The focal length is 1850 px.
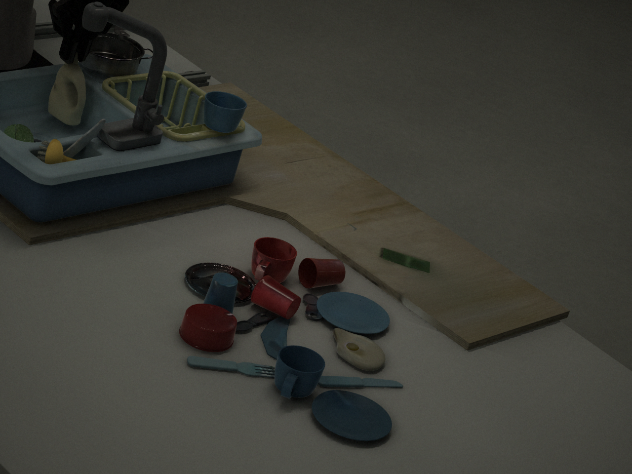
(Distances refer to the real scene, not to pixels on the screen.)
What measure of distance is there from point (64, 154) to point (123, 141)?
0.079 metres

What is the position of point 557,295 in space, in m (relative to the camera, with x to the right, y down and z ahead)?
(0.555, 0.135, 4.249)

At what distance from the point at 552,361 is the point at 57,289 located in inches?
26.17

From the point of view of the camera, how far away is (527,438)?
2.283m

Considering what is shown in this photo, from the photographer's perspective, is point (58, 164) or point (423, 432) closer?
point (423, 432)

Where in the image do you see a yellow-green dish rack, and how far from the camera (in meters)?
(169, 132), 2.529 meters

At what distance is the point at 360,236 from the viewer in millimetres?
2613

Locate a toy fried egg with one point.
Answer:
(348, 348)

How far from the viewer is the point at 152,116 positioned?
2.467 m

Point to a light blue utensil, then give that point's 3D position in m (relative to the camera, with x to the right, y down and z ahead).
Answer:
(328, 379), at (0.015, 0.175, 2.275)

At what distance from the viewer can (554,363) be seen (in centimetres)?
246.0

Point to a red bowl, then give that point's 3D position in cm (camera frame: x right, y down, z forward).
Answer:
[214,337], at (-12.5, 12.3, 226.2)

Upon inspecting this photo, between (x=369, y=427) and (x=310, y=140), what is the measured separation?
0.743m

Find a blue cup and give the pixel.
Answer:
(218, 112)

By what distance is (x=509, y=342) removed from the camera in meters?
2.480

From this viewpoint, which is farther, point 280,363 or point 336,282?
point 336,282

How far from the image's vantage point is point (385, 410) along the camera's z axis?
7.403 feet

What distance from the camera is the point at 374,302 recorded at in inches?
96.97

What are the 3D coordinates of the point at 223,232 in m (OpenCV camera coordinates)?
(-0.127, -0.006, 2.545)

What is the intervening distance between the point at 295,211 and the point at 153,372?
49.8 centimetres

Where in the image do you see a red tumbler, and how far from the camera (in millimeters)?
[308, 270], 2486 millimeters

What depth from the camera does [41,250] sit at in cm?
238.2
